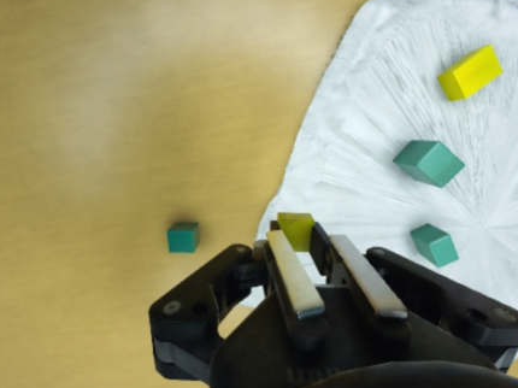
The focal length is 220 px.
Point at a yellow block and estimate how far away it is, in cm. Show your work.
Location: (460, 75)
Endpoints: (460, 59), (480, 87)
Size in pixels = √((480 − 460)² + (87 − 59)²) = 34 px
True size ≈ 3.2 cm
Distance = focal length × true size / size in pixels = 220 × 3.2 / 34 = 20.7 cm
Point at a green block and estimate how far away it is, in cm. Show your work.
Location: (436, 169)
Endpoints: (407, 143), (449, 180)
Size in pixels = √((449 − 407)² + (180 − 143)²) = 56 px
True size ≈ 5.3 cm
Distance = focal length × true size / size in pixels = 220 × 5.3 / 56 = 20.8 cm
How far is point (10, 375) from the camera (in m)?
0.36
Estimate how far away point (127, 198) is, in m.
0.27
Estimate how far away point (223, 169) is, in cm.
25.6
